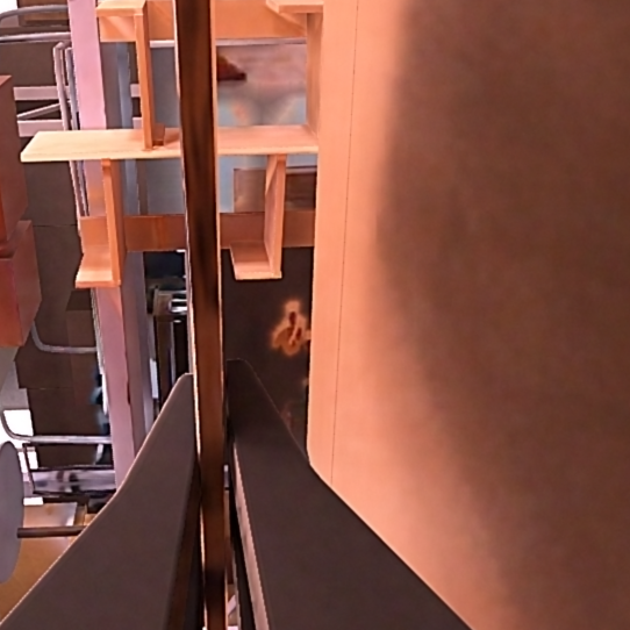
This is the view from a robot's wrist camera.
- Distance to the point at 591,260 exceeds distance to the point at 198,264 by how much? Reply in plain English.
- The point at 591,260 sits deeper in the scene than the point at 198,264, by 12.8 centimeters.
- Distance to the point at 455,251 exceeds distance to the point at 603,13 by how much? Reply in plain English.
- The point at 455,251 sits deeper in the scene than the point at 603,13, by 10.9 centimeters.
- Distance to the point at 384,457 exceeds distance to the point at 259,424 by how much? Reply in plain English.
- The point at 384,457 sits deeper in the scene than the point at 259,424, by 33.2 centimeters.
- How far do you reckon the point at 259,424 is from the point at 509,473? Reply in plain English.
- A straight line from the point at 259,424 to the point at 509,473 would be 18.3 centimeters long.
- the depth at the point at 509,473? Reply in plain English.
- The point at 509,473 is at a depth of 25.6 centimeters.
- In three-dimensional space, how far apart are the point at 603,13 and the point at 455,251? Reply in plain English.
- The direct distance between the point at 603,13 and the point at 455,251 works out to 11.9 centimeters.
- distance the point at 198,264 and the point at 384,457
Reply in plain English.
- Taking depth into account, the point at 198,264 and the point at 384,457 are 36.1 centimeters apart.
